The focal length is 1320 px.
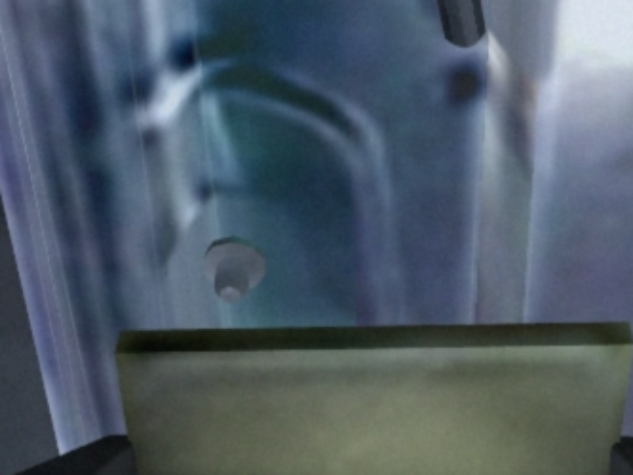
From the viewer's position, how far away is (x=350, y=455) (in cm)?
10.6

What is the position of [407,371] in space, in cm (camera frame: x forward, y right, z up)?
(10.0, 0.7, -1.0)

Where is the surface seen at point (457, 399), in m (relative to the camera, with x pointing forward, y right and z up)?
(0.101, 0.011, -0.012)

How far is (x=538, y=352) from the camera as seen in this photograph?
0.10m

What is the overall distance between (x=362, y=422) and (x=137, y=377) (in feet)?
0.06

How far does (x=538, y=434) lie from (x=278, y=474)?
0.02m

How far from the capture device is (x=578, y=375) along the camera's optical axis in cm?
9.9

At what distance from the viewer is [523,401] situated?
0.10 metres

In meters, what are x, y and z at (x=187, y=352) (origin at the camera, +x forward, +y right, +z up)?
(0.100, -0.010, -0.009)

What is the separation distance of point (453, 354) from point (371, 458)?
1.3 centimetres

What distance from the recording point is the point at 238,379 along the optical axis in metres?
0.10

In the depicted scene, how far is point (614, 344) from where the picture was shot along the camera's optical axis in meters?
0.10

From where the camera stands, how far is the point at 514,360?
9.8cm

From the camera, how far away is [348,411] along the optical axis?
0.10 m

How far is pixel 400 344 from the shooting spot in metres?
0.10

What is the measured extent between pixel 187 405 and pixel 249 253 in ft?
0.10
